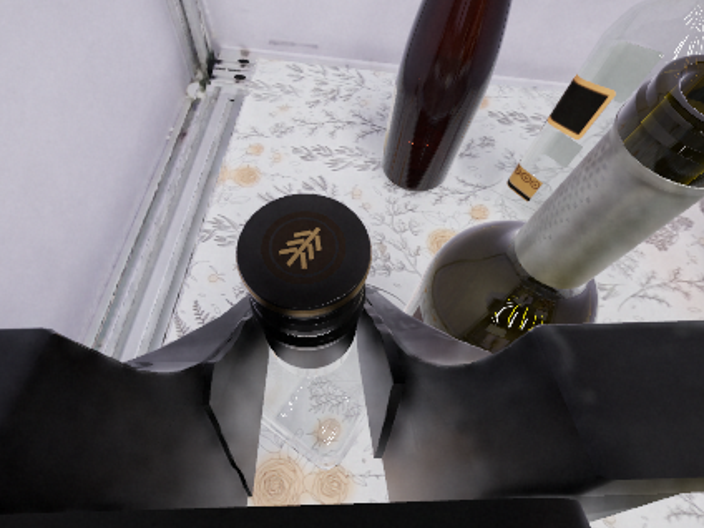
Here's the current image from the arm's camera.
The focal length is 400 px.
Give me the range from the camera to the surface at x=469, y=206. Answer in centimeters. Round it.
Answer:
Roughly 44 centimeters.
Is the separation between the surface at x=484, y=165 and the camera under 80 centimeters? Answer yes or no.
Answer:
Yes.
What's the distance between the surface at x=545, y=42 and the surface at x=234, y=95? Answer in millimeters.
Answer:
Roughly 381 millimeters.
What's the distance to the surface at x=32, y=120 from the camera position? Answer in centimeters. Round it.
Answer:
Roughly 30 centimeters.
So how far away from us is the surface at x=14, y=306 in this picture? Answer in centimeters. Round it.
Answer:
Roughly 30 centimeters.
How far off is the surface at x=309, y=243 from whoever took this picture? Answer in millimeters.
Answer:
Roughly 86 millimeters.
